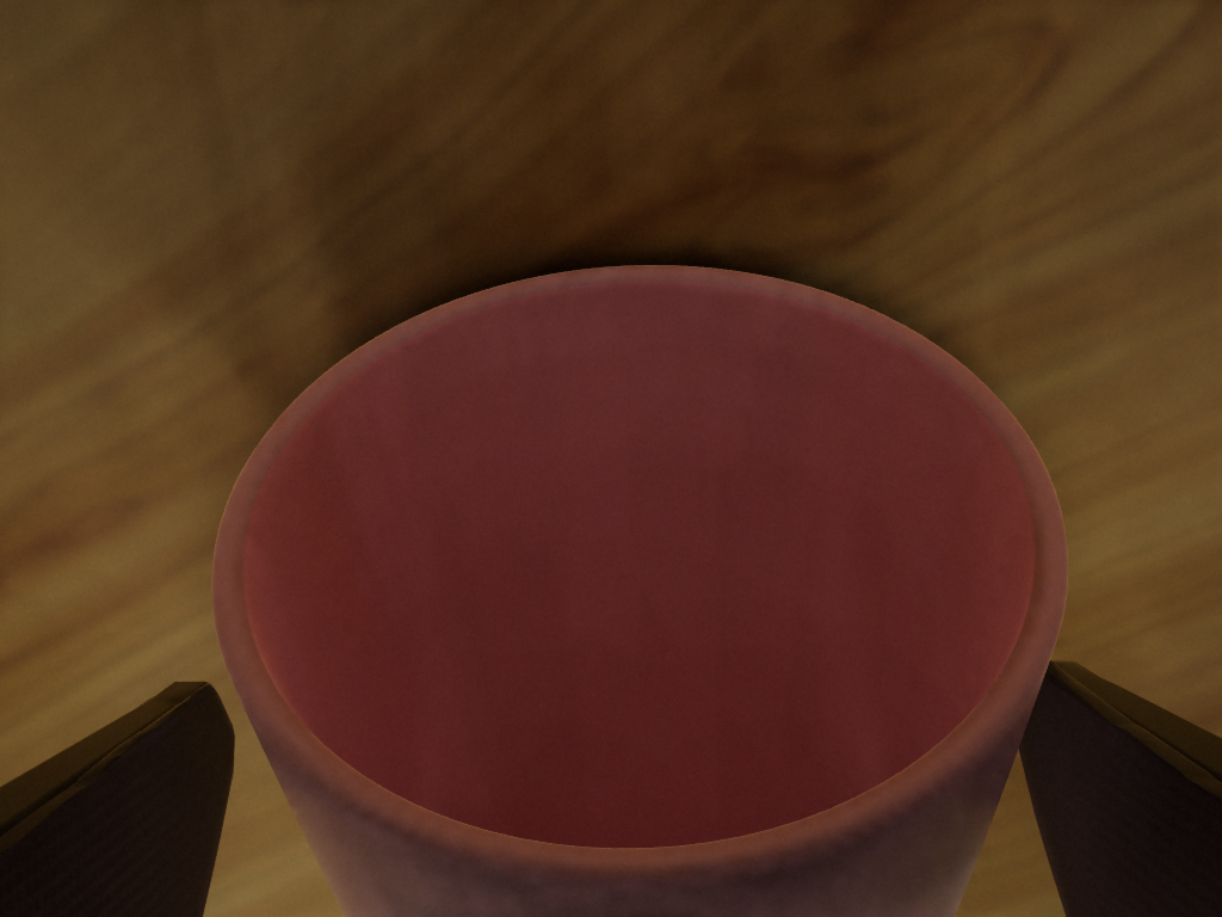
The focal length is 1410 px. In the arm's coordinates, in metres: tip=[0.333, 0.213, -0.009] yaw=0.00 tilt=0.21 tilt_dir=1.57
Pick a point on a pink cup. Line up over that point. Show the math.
Pink cup: pixel (526, 514)
Spot straight below the gripper: (618, 452)
Error right in the picture ~ -0.012 m
Error up in the picture ~ -0.007 m
Picture right, in the arm's axes = (cos(yaw), sin(yaw)) = (cos(0.00), sin(0.00)) = (1.000, 0.000)
Picture up, in the arm's axes = (-sin(yaw), cos(yaw)) = (0.000, 1.000)
Move = error right * picture right + error up * picture up = -0.012 * (1.000, 0.000) + (-0.007) * (0.000, 1.000) = (-0.012, -0.007) m
New position = tip + move = (0.333, 0.213) + (-0.012, -0.007) = (0.321, 0.206) m
Length of the move = sqrt((-0.012)**2 + (-0.007)**2) = 0.014 m
Already lined up (within 0.02 m)? 0.014 < 0.02, so yes
